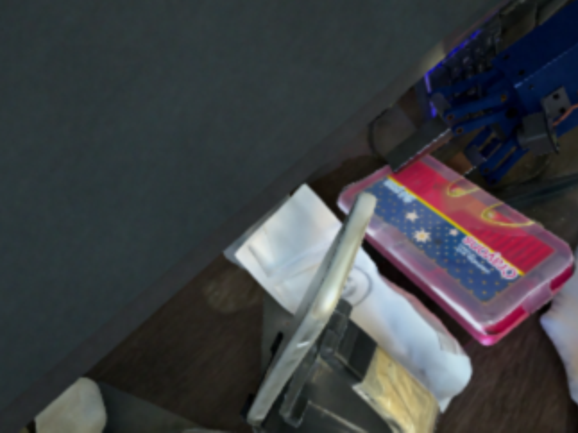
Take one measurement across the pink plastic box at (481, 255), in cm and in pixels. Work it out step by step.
Real size ≈ 16.5 cm
Opposite edges: (382, 166), (539, 307)
Apparent size = √((539 - 382)² + (307 - 166)²) = 211 px
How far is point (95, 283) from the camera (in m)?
0.243
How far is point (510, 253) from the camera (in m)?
0.383
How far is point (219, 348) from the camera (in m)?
0.423
